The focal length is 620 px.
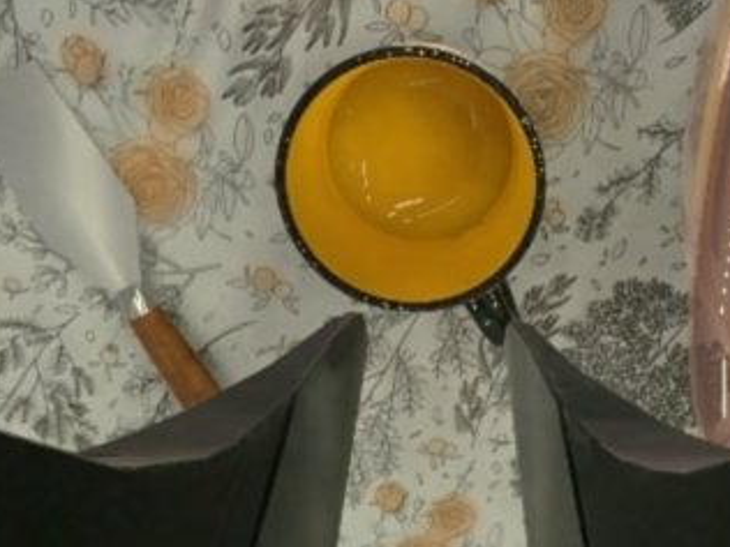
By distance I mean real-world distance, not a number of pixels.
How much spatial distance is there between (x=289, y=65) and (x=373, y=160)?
53mm

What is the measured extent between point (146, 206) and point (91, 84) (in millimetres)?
56

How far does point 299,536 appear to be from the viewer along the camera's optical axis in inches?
3.87

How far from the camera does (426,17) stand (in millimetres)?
263

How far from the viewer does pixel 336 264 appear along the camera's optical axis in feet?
0.738

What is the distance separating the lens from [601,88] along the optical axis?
0.859ft

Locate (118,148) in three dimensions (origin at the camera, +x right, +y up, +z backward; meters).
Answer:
(-0.104, 0.055, -0.305)

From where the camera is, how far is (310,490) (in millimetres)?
105

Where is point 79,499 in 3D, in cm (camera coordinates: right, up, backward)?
(-1.8, -1.5, -4.5)

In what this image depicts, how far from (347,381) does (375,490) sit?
0.249 metres

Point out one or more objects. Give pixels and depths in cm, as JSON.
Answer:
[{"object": "yellow cup", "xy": [423, 215], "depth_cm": 28.6}, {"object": "metal spatula", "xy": [51, 171], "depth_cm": 31.0}]

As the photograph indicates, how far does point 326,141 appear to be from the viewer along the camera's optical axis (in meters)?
0.270

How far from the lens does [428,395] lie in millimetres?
332

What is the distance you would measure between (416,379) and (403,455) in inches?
2.00

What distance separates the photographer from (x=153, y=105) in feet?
0.967
